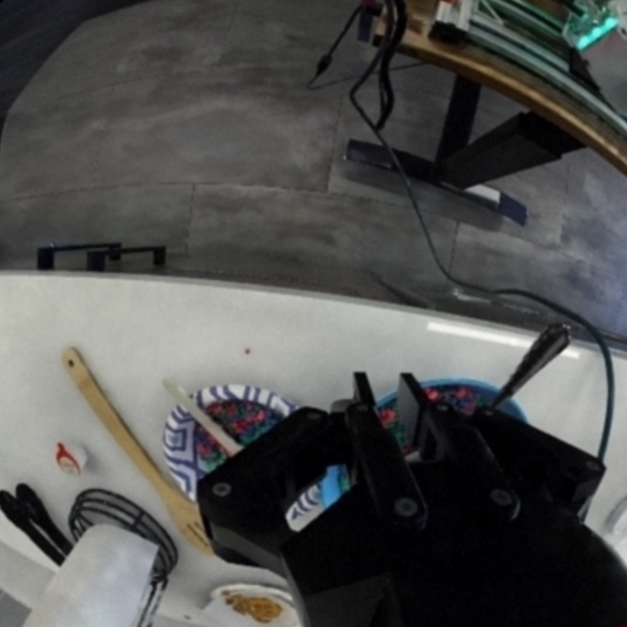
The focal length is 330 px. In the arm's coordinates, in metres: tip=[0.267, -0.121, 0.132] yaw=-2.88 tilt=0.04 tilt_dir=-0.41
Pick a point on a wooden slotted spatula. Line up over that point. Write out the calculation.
Wooden slotted spatula: at (193, 526)
Spot straight below the gripper: (361, 338)
Error right in the picture ≈ -0.177 m
Error up in the picture ≈ -0.226 m
Picture right, in the arm's axes = (cos(yaw), sin(yaw)) = (cos(-2.88), sin(-2.88)) = (-0.966, -0.259)
Picture up, in the arm's axes = (-sin(yaw), cos(yaw)) = (0.259, -0.966)
Move = error right * picture right + error up * picture up = -0.177 * (-0.966, -0.259) + (-0.226) * (0.259, -0.966) = (0.112, 0.264) m
Goal = tip + move = (0.267, -0.121) + (0.112, 0.264) = (0.379, 0.143) m
Length of the move = sqrt(0.112^2 + 0.264^2) = 0.287 m
Lined up before moving (within 0.02 m)? 0.287 >= 0.02, so no
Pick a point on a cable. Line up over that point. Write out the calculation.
Cable: at (608, 383)
Spot straight below the gripper: (361, 338)
Error right in the picture ≈ 0.256 m
Error up in the picture ≈ -0.026 m
Picture right, in the arm's axes = (cos(yaw), sin(yaw)) = (cos(-2.88), sin(-2.88)) = (-0.966, -0.259)
Picture up, in the arm's axes = (-sin(yaw), cos(yaw)) = (0.259, -0.966)
Move = error right * picture right + error up * picture up = 0.256 * (-0.966, -0.259) + (-0.026) * (0.259, -0.966) = (-0.254, -0.041) m
Goal = tip + move = (0.267, -0.121) + (-0.254, -0.041) = (0.013, -0.162) m
Length of the move = sqrt((-0.254)^2 + (-0.041)^2) = 0.257 m
Lined up before moving (within 0.02 m)? 0.257 >= 0.02, so no
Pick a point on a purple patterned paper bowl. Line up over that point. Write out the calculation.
Purple patterned paper bowl: at (189, 465)
Spot straight below the gripper: (361, 338)
Error right in the picture ≈ -0.154 m
Error up in the picture ≈ -0.119 m
Picture right, in the arm's axes = (cos(yaw), sin(yaw)) = (cos(-2.88), sin(-2.88)) = (-0.966, -0.259)
Picture up, in the arm's axes = (-sin(yaw), cos(yaw)) = (0.259, -0.966)
Move = error right * picture right + error up * picture up = -0.154 * (-0.966, -0.259) + (-0.119) * (0.259, -0.966) = (0.118, 0.155) m
Goal = tip + move = (0.267, -0.121) + (0.118, 0.155) = (0.385, 0.034) m
Length of the move = sqrt(0.118^2 + 0.155^2) = 0.195 m
Lined up before moving (within 0.02 m)? 0.195 >= 0.02, so no
